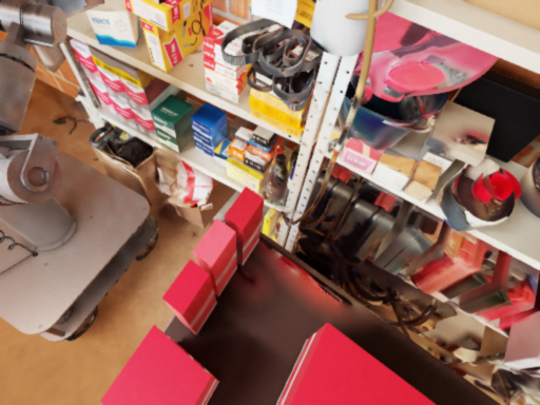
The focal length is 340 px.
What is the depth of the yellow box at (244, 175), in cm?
123.2
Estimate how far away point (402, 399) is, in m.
0.471
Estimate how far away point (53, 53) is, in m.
1.119
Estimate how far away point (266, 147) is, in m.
1.077
